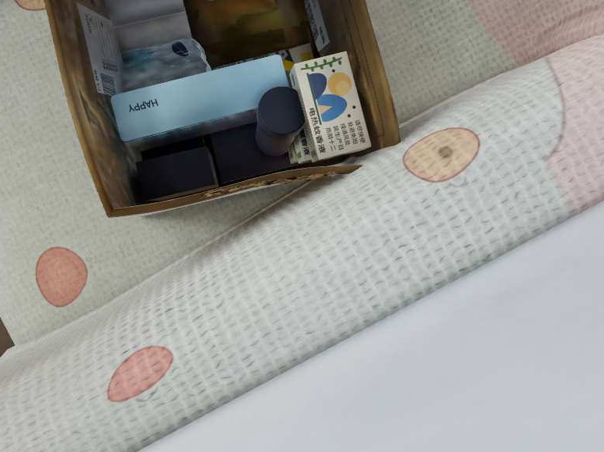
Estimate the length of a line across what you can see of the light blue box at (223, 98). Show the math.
Physical size: about 15.3 cm
Opposite edges: (117, 125), (288, 83)
Size in the image = sqrt((288 - 117)^2 + (125 - 83)^2) = 176 px
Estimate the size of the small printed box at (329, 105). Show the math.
Physical size: about 8.4 cm
Opposite edges: (317, 58), (342, 155)
Size in the image = sqrt((342 - 317)^2 + (155 - 58)^2) = 100 px
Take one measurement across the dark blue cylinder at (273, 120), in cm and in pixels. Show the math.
Physical size: about 4.1 cm
Opposite edges: (257, 120), (304, 122)
Size in the image = sqrt((304 - 257)^2 + (122 - 120)^2) = 47 px
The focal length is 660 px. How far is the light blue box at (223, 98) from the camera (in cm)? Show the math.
Distance from the camera = focal length * physical size / size in the image = 660 * 15.3 / 176 = 57.4 cm
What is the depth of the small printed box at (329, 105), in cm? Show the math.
Distance from the camera = focal length * physical size / size in the image = 660 * 8.4 / 100 = 55.4 cm
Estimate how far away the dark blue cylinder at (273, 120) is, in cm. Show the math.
Distance from the camera = focal length * physical size / size in the image = 660 * 4.1 / 47 = 57.6 cm
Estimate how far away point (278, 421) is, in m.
0.373
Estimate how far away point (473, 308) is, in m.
0.392
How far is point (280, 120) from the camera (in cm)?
57.3
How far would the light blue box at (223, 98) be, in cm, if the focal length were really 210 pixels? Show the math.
Distance from the camera = focal length * physical size / size in the image = 210 * 15.3 / 176 = 18.3 cm
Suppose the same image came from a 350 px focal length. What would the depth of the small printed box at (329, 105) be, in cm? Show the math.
Distance from the camera = focal length * physical size / size in the image = 350 * 8.4 / 100 = 29.4 cm
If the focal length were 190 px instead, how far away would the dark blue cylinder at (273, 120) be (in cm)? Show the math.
Distance from the camera = focal length * physical size / size in the image = 190 * 4.1 / 47 = 16.6 cm
